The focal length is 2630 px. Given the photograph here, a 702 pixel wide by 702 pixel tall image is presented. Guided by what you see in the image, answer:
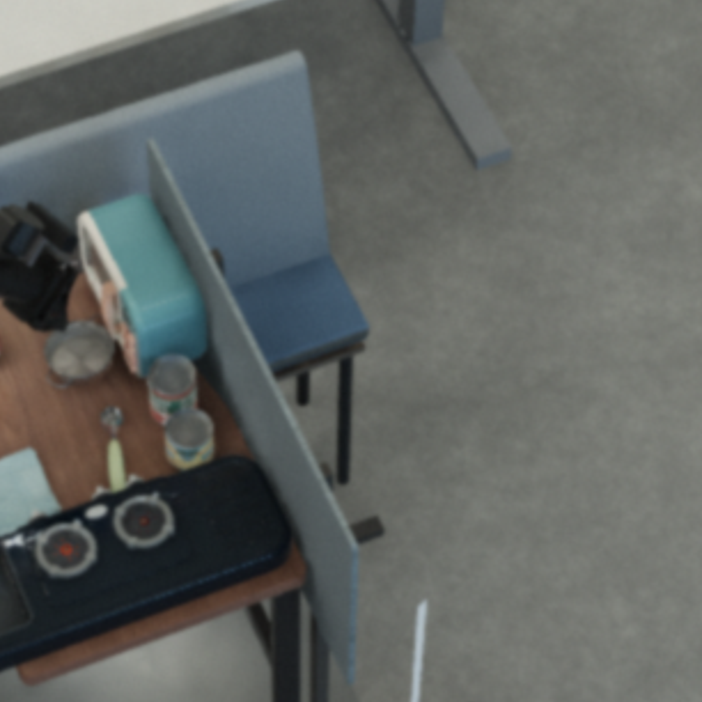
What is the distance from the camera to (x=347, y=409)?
4216 millimetres

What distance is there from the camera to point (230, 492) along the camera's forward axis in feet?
11.599

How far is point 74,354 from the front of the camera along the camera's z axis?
12.167 feet

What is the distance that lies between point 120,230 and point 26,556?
0.479m

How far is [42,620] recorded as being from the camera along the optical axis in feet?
11.224

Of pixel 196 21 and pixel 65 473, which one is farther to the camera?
pixel 196 21

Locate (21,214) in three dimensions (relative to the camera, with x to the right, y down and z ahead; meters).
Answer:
(-0.438, -0.181, 3.493)

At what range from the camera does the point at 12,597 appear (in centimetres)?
347.3

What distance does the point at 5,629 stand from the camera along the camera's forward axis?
344.7cm

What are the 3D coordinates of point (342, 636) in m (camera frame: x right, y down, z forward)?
(-0.011, 0.375, 3.480)

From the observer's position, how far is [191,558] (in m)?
3.477

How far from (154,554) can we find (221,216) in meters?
0.655

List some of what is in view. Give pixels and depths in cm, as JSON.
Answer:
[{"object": "silver metal pot", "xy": [76, 345], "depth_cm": 371.7}]

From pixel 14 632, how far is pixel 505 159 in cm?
171.3

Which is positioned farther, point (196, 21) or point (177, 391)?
point (196, 21)

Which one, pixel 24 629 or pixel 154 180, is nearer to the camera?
pixel 24 629

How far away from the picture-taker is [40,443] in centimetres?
362.6

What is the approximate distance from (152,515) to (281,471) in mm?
181
